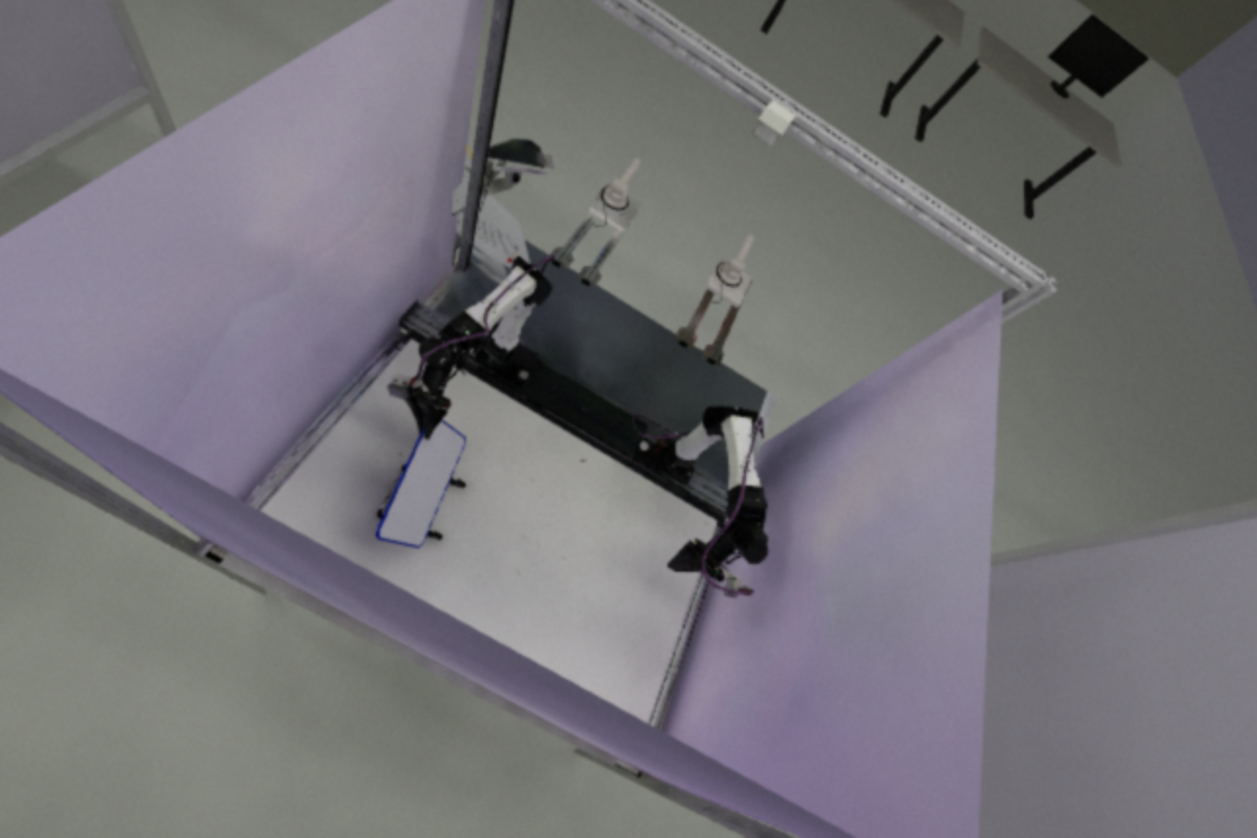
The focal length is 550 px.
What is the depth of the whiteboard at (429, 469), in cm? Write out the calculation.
True span ≈ 30.0 cm
Endpoints: (396, 544), (449, 425)
Span in the image = sqrt((449 - 396)^2 + (544 - 425)^2) = 130 px
Distance = focal length * true span / span in the image = 550 * 30.0 / 130 = 126.9 cm
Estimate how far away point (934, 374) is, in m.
1.221
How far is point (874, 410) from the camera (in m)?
1.375
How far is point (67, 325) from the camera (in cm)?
64.8
